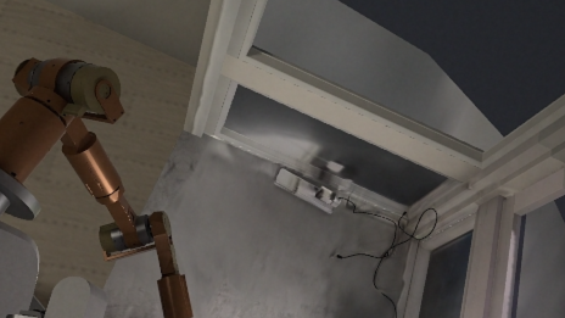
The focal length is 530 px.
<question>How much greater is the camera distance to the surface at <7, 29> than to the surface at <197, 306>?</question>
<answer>~0.73 m.</answer>
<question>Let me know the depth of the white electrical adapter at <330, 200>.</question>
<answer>~1.62 m.</answer>
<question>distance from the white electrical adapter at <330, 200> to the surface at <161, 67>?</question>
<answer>~1.09 m.</answer>
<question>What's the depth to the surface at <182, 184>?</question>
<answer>~1.59 m.</answer>
